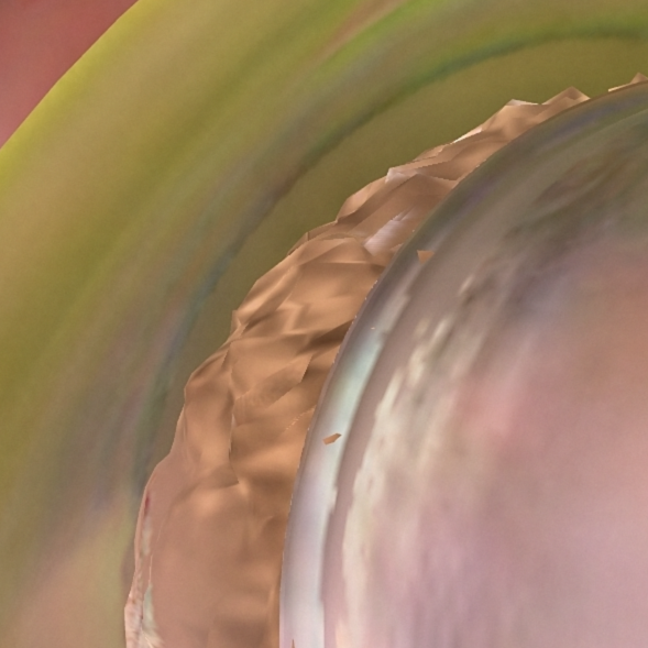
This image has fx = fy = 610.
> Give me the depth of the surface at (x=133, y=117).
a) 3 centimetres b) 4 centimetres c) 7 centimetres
c
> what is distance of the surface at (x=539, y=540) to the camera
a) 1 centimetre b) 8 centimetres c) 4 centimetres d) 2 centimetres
b
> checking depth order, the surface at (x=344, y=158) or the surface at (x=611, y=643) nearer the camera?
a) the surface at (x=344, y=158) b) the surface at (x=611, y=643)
b
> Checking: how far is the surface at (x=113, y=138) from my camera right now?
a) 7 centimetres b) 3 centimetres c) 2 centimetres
a
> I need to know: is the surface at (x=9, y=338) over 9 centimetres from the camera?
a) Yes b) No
b
